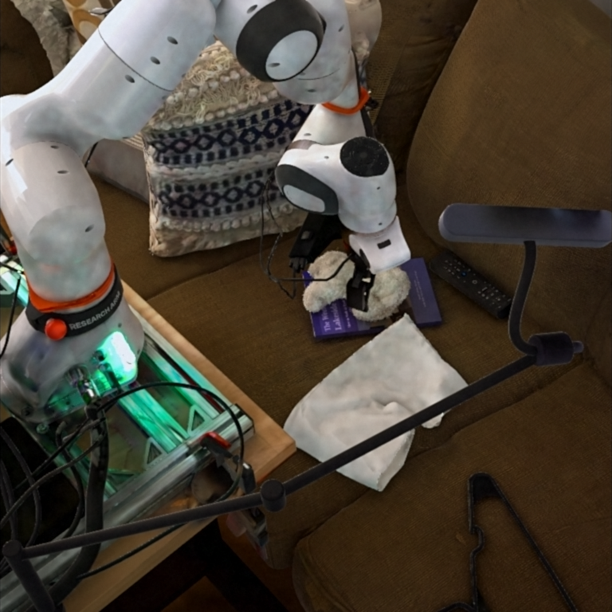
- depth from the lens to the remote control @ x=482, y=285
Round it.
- Somewhere near 206 centimeters.
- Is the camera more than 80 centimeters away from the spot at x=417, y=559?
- Yes
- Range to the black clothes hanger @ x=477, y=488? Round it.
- Approximately 180 centimeters.
